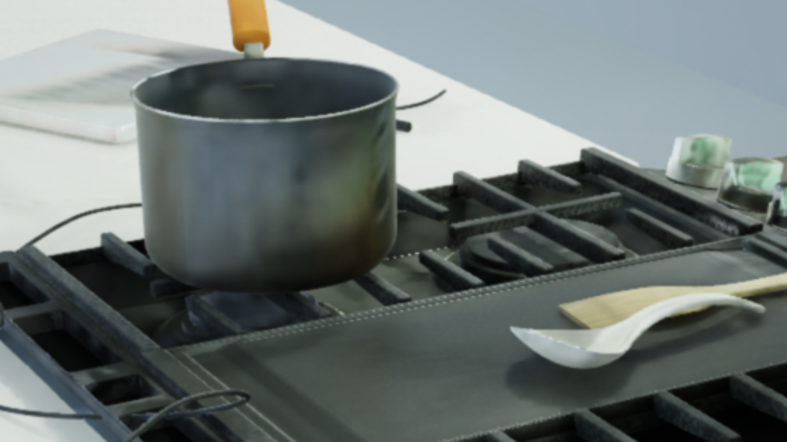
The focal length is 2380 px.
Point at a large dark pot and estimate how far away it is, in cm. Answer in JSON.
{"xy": [316, 178], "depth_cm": 162.2}
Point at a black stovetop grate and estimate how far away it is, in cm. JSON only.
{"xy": [655, 191], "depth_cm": 190.6}
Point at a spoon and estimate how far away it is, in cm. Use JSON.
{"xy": [595, 347], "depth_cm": 156.2}
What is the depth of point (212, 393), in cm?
137.1
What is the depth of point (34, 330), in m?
1.63
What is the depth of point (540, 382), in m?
1.52
